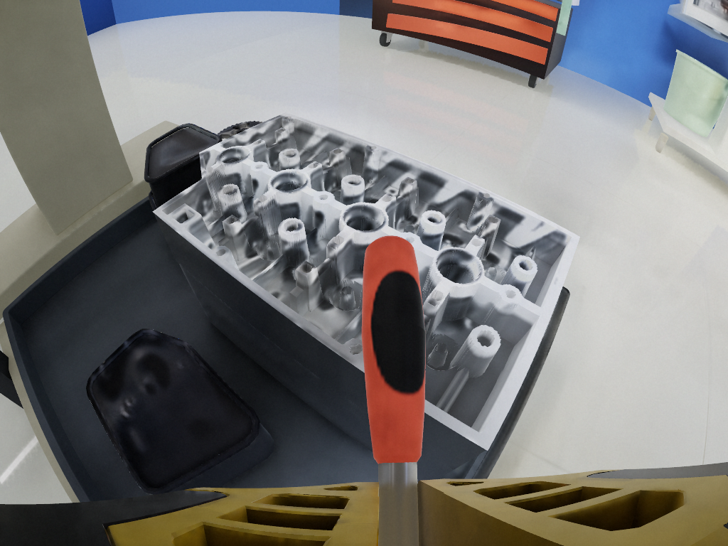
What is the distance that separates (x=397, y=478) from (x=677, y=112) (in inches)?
74.76

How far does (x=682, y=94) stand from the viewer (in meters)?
1.016

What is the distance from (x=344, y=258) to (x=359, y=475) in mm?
220

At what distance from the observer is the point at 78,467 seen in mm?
276

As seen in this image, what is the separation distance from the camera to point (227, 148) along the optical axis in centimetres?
37.6

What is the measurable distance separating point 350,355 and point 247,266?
15.1 cm

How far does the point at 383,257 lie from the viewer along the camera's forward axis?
3.45 inches

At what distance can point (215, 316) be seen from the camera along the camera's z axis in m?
0.392

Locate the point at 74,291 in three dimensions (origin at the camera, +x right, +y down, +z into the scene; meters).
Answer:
(-0.475, 0.030, 0.459)

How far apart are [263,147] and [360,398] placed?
0.981 ft

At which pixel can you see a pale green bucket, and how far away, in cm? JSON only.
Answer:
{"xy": [698, 82], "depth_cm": 90.6}

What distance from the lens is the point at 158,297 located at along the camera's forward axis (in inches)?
18.19

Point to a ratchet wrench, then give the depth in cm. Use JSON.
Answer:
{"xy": [396, 270], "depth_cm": 8.5}

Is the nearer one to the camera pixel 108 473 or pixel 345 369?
pixel 345 369

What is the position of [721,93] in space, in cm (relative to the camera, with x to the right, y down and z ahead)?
(152.6, -76.5, 85.2)

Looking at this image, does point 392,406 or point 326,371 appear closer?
point 392,406

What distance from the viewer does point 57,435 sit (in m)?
0.286

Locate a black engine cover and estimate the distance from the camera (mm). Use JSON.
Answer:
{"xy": [163, 445], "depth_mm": 256}

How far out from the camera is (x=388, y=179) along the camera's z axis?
0.396 m

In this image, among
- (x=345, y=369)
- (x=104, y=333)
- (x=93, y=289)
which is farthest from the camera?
(x=93, y=289)
